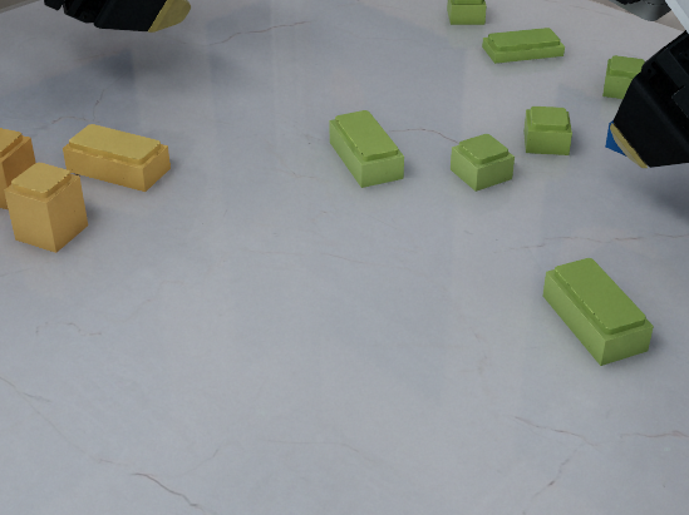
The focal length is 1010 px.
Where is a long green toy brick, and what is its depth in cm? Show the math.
Location: (594, 317)
Edges: (560, 265), (634, 355)
Size in the image = √((634 - 560)² + (355 - 265)²) = 117 px
Real size ≈ 6.6 cm
Depth = focal length · real size / size in the image = 1010 · 6.6 / 117 = 57.0 cm
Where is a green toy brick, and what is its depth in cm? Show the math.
Location: (515, 41)
Edges: (484, 49), (560, 41)
Size in the image = √((560 - 484)² + (49 - 41)²) = 76 px
Real size ≈ 6.5 cm
Depth = focal length · real size / size in the image = 1010 · 6.5 / 76 = 86.4 cm
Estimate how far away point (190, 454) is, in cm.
49.8
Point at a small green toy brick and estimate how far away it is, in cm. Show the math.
Location: (546, 123)
Edges: (523, 130), (571, 130)
Size in the image = 571 - 523 = 48 px
Real size ≈ 3.6 cm
Depth = focal length · real size / size in the image = 1010 · 3.6 / 48 = 75.8 cm
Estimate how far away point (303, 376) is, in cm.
54.5
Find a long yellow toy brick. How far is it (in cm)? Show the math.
Location: (89, 154)
Edges: (66, 144), (168, 170)
Size in the image = √((168 - 66)² + (170 - 144)²) = 105 px
Real size ≈ 7.1 cm
Depth = focal length · real size / size in the image = 1010 · 7.1 / 105 = 68.3 cm
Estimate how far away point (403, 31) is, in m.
0.90
